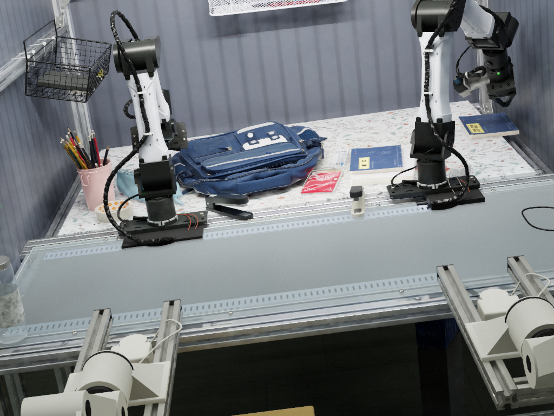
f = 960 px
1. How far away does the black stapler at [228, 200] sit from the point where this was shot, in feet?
7.0 feet
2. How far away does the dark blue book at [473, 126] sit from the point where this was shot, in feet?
8.3 feet
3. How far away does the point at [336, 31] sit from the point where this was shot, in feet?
9.2 feet
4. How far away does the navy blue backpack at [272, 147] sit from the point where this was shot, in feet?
8.0 feet
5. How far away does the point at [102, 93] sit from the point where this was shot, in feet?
9.4 feet
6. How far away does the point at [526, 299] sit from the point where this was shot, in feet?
4.5 feet
